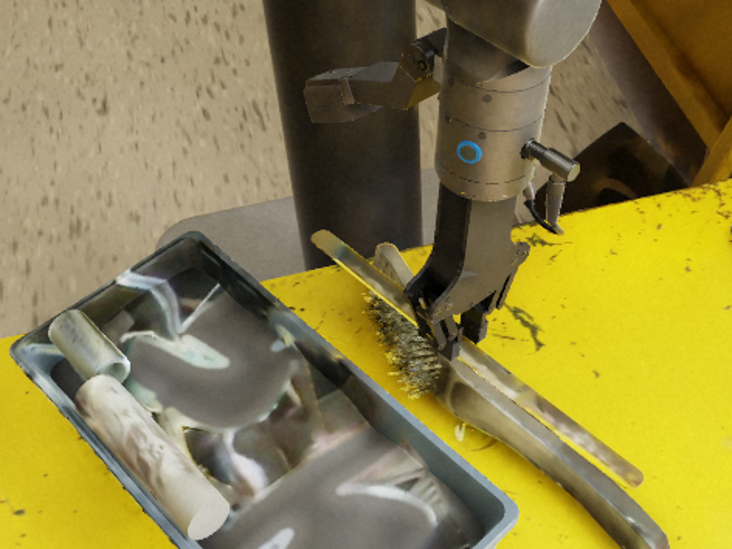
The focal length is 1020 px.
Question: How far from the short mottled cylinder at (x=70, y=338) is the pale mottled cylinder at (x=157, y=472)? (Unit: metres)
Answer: Approximately 0.133 metres

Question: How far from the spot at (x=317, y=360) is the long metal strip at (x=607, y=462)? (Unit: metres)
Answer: Approximately 0.217 metres

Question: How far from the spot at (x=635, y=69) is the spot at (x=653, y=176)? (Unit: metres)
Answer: Approximately 0.286 metres

